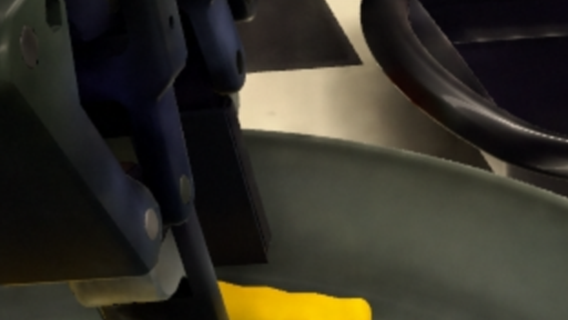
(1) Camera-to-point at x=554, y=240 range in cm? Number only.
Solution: 28.5
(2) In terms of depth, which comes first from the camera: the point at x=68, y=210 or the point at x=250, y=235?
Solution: point at x=68, y=210
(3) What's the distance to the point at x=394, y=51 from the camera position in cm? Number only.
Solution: 36.8
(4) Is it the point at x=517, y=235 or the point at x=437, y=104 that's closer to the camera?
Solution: point at x=517, y=235
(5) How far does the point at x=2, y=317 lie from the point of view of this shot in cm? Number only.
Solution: 30.1
